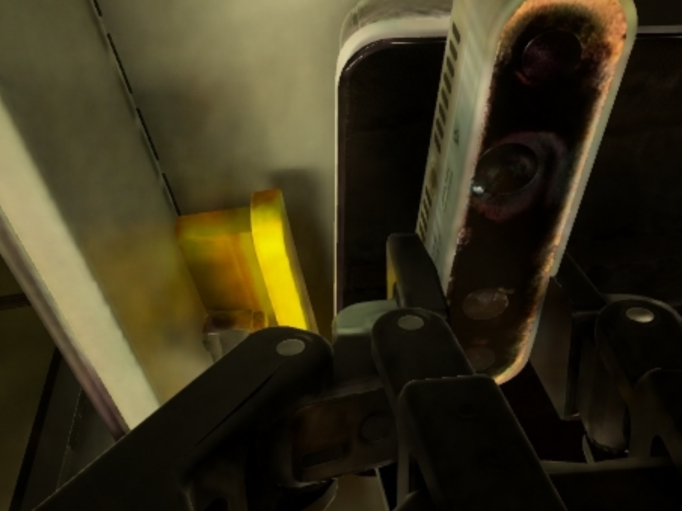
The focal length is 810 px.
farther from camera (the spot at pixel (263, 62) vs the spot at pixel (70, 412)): spot at pixel (70, 412)
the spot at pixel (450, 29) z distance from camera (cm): 13.3
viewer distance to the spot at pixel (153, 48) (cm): 18.4
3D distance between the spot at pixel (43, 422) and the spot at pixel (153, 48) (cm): 10.5
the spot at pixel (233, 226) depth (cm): 21.0
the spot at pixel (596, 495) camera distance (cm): 9.1
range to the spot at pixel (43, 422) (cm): 21.7
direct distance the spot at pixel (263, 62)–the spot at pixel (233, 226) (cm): 4.4
